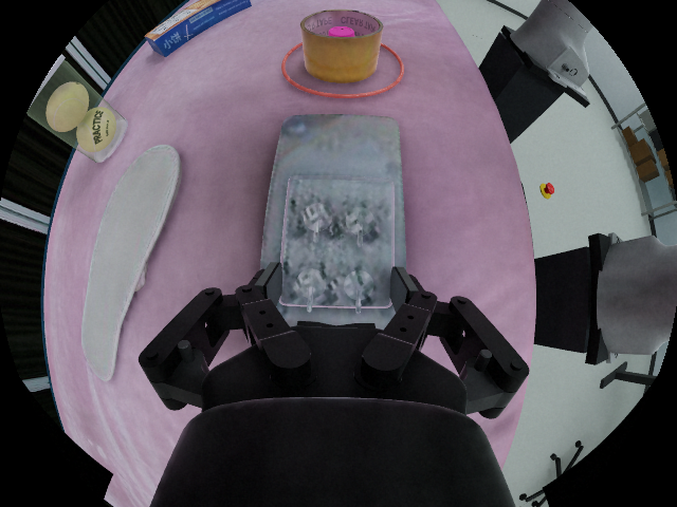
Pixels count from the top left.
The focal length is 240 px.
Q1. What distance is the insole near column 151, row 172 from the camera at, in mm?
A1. 177 millimeters

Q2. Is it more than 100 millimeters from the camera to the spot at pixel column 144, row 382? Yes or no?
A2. Yes

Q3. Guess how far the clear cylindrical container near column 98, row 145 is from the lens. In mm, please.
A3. 167 millimeters

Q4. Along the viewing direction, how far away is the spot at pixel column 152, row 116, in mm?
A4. 205 millimeters

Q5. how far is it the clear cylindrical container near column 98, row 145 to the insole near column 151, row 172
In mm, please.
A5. 134 millimeters

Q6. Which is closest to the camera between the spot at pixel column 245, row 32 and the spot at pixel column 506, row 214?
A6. The spot at pixel column 506, row 214

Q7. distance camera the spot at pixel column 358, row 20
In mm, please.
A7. 174 millimeters

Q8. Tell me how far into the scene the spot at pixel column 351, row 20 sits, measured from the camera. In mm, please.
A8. 176 millimeters

